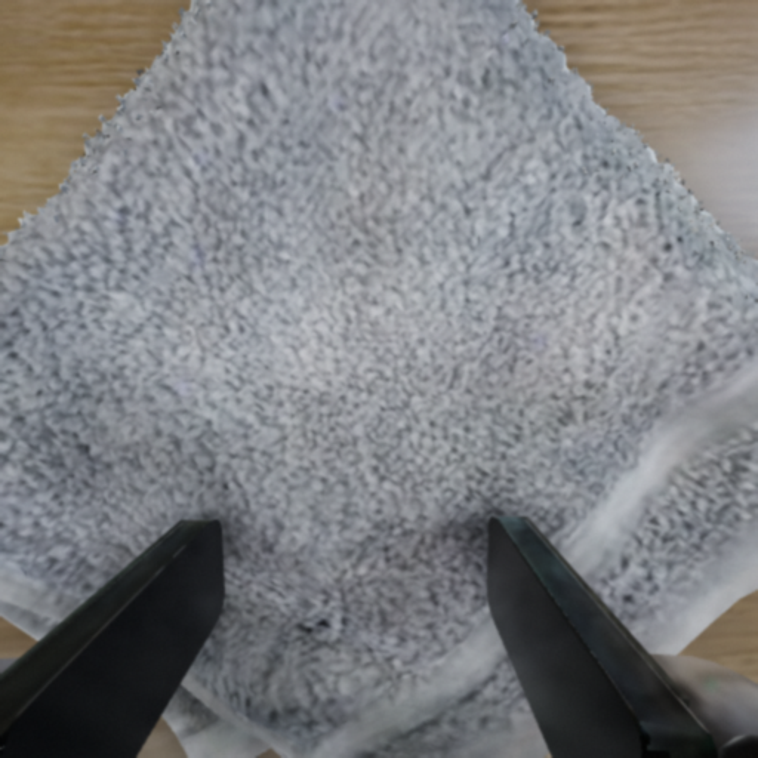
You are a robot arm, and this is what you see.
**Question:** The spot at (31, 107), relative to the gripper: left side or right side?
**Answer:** left

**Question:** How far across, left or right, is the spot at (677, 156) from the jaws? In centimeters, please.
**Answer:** right 8.6 cm

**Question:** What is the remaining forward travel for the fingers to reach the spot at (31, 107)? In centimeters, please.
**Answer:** 2.5 cm

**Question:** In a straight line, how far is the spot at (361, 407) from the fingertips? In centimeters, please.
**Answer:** 3.1 cm

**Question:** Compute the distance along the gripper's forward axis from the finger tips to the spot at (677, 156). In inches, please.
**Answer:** 1.0 in

